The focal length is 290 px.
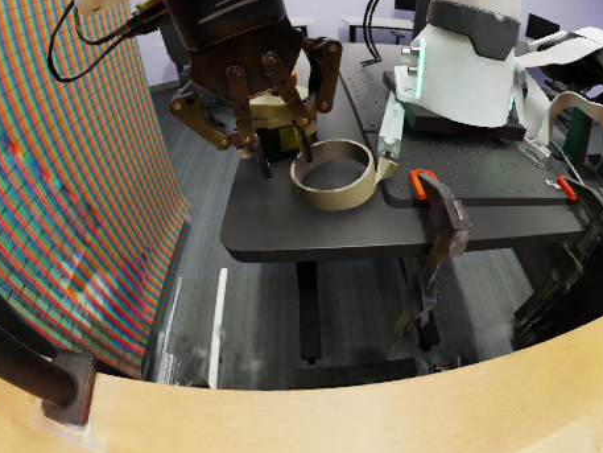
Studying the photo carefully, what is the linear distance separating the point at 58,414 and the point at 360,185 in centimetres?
30.1

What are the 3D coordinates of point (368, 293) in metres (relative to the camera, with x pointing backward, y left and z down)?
(-1.152, -0.276, 0.276)

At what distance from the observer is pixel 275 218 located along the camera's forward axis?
27.1 centimetres

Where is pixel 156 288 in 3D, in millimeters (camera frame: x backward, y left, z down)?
(-997, 551, 236)

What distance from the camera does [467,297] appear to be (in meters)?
1.091

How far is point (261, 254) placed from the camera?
0.249 m

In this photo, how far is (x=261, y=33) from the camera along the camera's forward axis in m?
0.168

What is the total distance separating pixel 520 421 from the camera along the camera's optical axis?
115mm

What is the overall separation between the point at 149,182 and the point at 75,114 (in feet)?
1.504

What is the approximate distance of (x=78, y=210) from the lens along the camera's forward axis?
0.604 meters

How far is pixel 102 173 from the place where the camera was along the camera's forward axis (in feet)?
2.317

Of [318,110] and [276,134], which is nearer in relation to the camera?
[318,110]

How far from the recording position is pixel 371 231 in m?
0.253

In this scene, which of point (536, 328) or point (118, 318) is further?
point (536, 328)

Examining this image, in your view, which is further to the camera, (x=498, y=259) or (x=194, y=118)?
(x=498, y=259)

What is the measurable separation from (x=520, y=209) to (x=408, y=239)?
15.7 centimetres

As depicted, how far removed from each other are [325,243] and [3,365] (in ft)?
0.815

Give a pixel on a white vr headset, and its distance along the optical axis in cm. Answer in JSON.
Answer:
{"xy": [574, 64], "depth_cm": 27.3}
